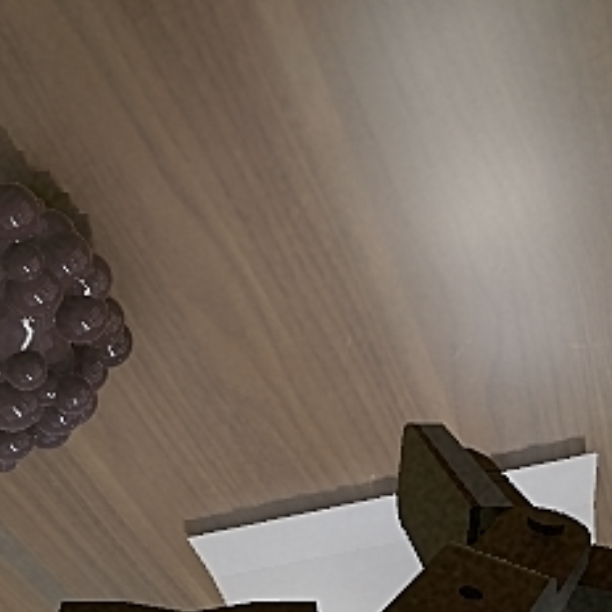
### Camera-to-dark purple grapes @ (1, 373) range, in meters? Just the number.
0.269

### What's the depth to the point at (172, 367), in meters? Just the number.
0.344

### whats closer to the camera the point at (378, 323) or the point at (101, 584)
point at (378, 323)

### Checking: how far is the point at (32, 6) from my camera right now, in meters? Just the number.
0.255

